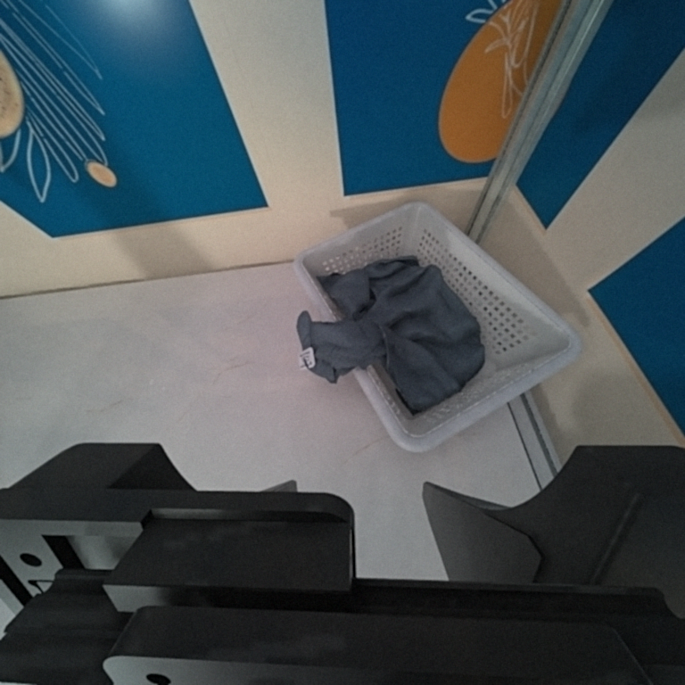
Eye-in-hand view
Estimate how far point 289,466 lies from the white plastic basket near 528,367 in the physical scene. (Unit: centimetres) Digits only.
34.1
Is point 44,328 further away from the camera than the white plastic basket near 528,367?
Yes
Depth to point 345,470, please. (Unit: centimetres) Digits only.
35.1
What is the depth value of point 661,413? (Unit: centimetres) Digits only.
24.0
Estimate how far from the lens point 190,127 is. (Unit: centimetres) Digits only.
32.8
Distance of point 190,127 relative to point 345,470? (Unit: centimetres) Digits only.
51.1
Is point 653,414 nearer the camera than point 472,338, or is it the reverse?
point 653,414
